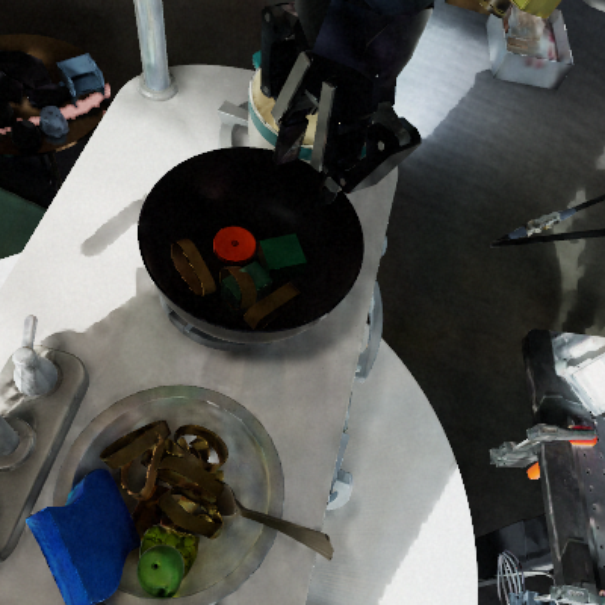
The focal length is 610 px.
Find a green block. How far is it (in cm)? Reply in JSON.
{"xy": [282, 262], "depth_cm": 50.4}
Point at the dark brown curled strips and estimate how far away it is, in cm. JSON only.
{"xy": [195, 480], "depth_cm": 47.6}
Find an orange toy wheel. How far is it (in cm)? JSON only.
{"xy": [229, 239], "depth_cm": 52.3}
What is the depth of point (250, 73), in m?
0.680
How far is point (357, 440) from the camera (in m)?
0.967
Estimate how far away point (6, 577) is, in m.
0.406
